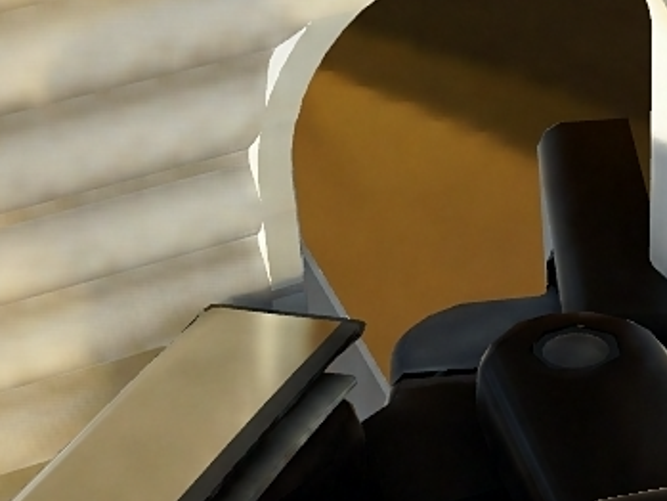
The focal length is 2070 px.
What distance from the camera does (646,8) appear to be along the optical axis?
16.41 inches

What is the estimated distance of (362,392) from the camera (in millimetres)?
379

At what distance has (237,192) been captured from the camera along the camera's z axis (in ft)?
0.404

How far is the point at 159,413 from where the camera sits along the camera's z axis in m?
0.115

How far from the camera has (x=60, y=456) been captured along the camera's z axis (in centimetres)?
11.1

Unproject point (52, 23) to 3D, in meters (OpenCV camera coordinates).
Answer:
(-0.015, -0.012, 0.114)

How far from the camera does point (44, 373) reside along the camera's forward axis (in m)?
0.126

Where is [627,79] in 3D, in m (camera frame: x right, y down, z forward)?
(0.062, -0.036, 0.432)

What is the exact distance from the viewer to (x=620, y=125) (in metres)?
0.162

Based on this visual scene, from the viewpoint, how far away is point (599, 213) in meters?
0.148

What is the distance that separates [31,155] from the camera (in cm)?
11.7
